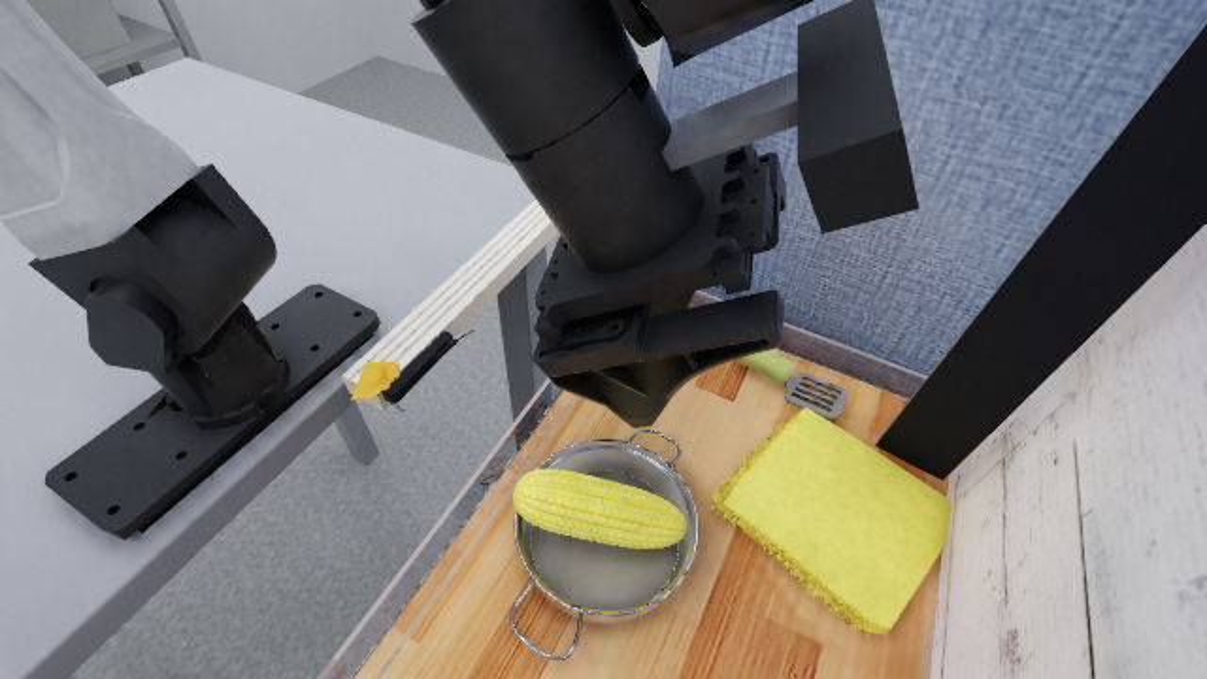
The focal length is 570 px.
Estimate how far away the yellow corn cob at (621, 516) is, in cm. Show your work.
Real size ~ 9.6 cm
Opposite edges: (515, 489), (684, 532)
Apparent size = sqrt((684 - 515)**2 + (532 - 489)**2) = 174 px
Distance from the camera = focal length * real size / apparent size = 570 * 9.6 / 174 = 31.4 cm
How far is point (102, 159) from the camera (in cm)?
24.3
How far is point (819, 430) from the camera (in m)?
0.380
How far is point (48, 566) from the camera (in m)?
0.308
